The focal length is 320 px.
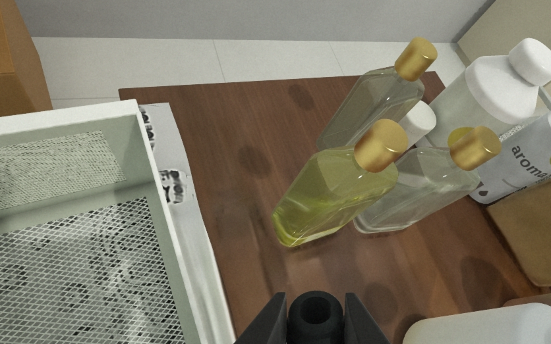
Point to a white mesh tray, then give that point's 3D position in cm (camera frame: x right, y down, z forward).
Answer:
[128,135], at (-9.3, -2.4, 23.3)

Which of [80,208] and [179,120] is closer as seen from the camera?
[80,208]

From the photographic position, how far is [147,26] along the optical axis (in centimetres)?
88.7

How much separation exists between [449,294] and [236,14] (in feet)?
2.868

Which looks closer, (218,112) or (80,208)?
(80,208)

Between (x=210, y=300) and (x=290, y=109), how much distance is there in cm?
23.7

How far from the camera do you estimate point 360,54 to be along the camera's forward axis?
1.144 meters

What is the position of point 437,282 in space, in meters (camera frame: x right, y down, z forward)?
(0.190, 0.129, 0.349)

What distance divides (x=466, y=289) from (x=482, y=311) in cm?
13.1

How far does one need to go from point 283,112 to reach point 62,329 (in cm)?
28.4

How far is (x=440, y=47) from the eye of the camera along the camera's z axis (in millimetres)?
1331

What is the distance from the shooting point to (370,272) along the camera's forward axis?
0.336 metres

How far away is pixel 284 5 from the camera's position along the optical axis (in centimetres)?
93.5

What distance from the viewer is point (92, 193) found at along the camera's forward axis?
0.295 metres

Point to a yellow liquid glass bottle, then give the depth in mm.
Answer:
[335, 178], 222 mm

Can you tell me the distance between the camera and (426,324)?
0.948 ft

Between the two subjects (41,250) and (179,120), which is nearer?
(41,250)

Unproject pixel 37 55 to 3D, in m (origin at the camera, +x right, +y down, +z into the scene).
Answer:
(-0.490, -0.250, 0.780)

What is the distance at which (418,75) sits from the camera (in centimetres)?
26.7
